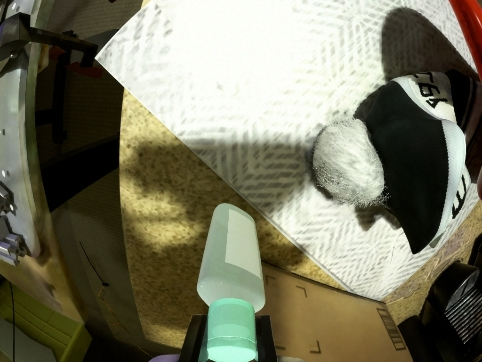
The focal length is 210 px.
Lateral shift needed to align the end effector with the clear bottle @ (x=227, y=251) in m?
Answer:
0.003 metres to the left.
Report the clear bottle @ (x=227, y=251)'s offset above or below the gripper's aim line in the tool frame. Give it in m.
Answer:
0.031 metres up.
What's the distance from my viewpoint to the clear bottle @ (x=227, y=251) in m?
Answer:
0.113 metres.
